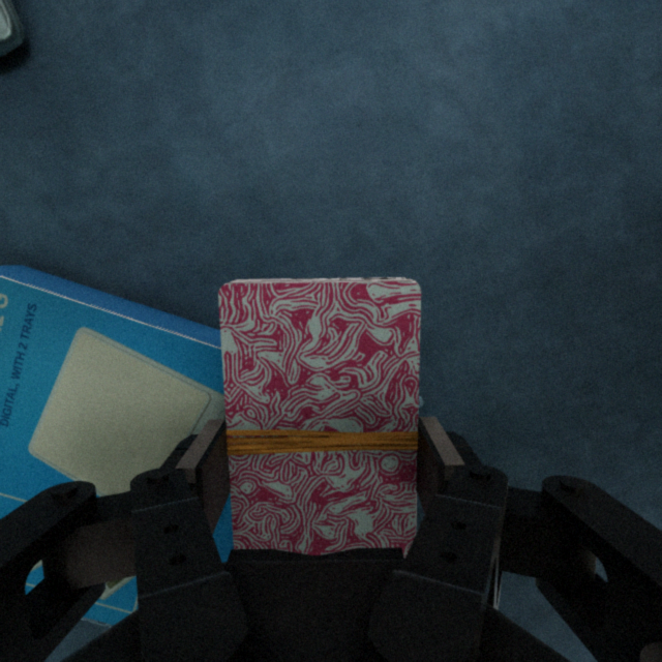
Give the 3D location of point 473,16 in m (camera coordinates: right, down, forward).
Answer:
(0.058, -0.130, 0.195)

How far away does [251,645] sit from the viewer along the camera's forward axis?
6.3 centimetres

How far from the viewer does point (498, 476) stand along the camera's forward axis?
10.8 cm

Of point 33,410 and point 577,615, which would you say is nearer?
point 577,615

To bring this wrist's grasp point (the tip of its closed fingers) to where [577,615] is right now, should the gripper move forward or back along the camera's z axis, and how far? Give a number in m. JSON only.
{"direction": "back", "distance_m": 0.059}

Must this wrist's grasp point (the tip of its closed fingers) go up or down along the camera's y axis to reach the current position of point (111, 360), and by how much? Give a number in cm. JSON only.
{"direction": "up", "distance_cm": 2.6}

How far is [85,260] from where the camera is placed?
0.212 meters

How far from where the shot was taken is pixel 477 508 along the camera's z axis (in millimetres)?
86

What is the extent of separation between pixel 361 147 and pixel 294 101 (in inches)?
1.34

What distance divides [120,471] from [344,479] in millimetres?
104

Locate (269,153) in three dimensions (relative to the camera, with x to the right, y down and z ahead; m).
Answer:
(-0.027, -0.076, 0.204)

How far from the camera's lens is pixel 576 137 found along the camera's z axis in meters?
0.203

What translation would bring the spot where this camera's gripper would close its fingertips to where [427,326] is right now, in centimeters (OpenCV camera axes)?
(4.7, -4.0, 6.6)

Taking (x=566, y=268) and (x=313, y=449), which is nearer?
(x=313, y=449)

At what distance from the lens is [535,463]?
229mm

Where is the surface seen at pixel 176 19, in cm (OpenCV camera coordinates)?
(-6.4, -12.8, 19.5)

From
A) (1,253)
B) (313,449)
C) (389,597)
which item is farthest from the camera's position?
(1,253)

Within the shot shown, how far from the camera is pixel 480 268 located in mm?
213

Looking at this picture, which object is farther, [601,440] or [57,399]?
[601,440]

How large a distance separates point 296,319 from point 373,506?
0.211ft

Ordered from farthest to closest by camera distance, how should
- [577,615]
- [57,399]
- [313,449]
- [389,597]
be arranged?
[57,399] > [313,449] > [577,615] > [389,597]

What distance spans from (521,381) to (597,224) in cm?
7.7

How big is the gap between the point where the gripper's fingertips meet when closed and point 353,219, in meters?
0.105

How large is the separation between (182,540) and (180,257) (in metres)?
0.156

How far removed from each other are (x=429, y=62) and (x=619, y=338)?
0.489ft

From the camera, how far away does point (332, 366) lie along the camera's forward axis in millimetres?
140

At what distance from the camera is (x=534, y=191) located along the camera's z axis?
0.207 metres
